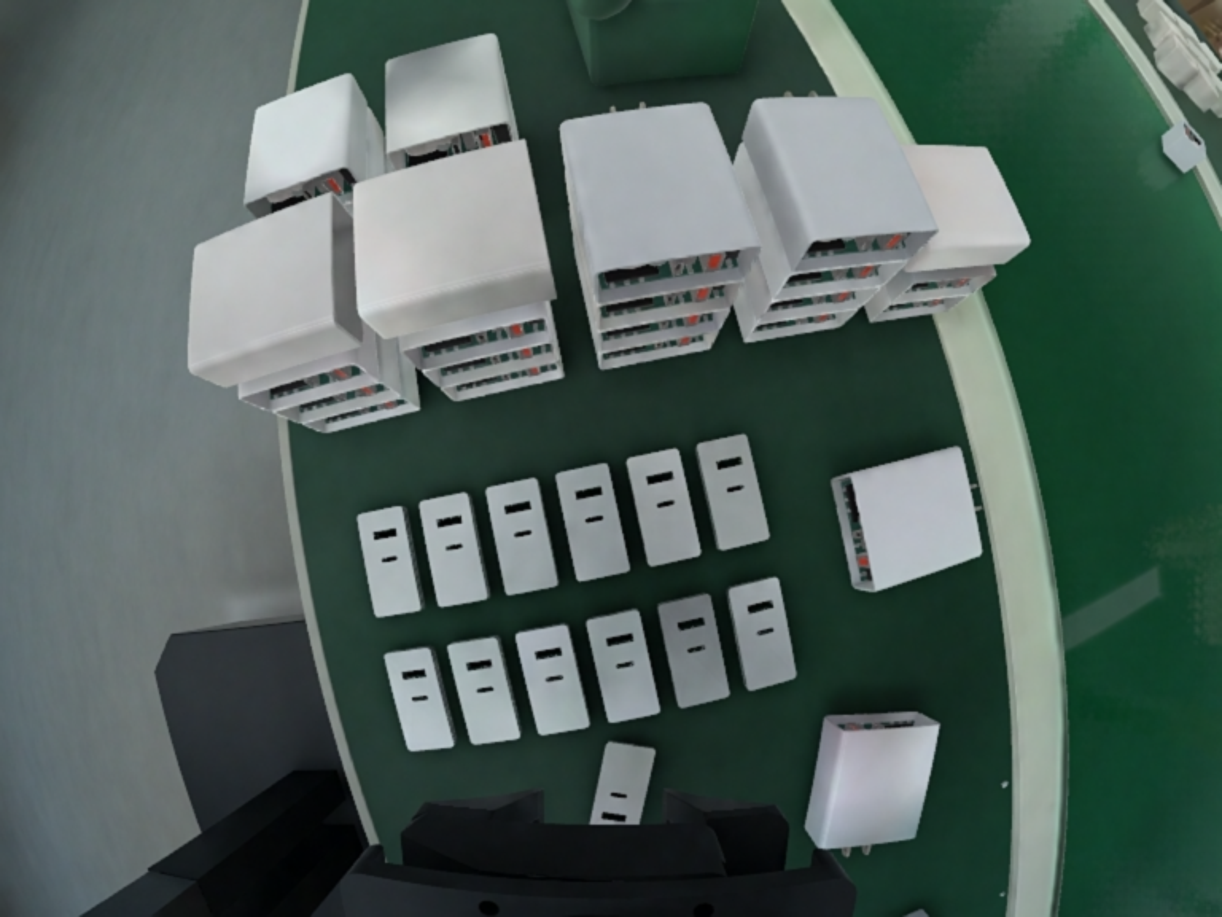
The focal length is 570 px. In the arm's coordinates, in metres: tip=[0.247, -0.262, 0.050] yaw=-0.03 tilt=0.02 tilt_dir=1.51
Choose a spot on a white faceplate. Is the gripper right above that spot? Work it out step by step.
White faceplate: at (614, 774)
Spot straight below the gripper: (604, 746)
Error right in the picture ≈ 0.004 m
Error up in the picture ≈ -0.012 m
Picture right, in the arm's axes = (cos(yaw), sin(yaw)) = (cos(-0.03), sin(-0.03)) = (1.000, -0.030)
Picture up, in the arm's axes = (-sin(yaw), cos(yaw)) = (0.030, 1.000)
Move = error right × picture right + error up × picture up = 0.004 × (1.000, -0.030) + (-0.012) × (0.030, 1.000) = (0.004, -0.012) m
Goal = tip + move = (0.247, -0.262) + (0.004, -0.012) = (0.251, -0.274) m
Length of the move = √(0.004² + (-0.012)²) = 0.013 m
Lined up (within 0.02 m)? 0.013 < 0.02, so yes
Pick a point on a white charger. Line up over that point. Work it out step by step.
White charger: at (871, 782)
Spot straight below the gripper: (604, 746)
Error right in the picture ≈ 0.121 m
Error up in the picture ≈ -0.017 m
Picture right, in the arm's axes = (cos(yaw), sin(yaw)) = (cos(-0.03), sin(-0.03)) = (1.000, -0.030)
Picture up, in the arm's axes = (-sin(yaw), cos(yaw)) = (0.030, 1.000)
Move = error right × picture right + error up × picture up = 0.121 × (1.000, -0.030) + (-0.017) × (0.030, 1.000) = (0.120, -0.021) m
Goal = tip + move = (0.247, -0.262) + (0.120, -0.021) = (0.367, -0.283) m
Length of the move = √(0.120² + (-0.021)²) = 0.122 m
Lined up before the move (within 0.02 m)? 0.122 ≥ 0.02, so no
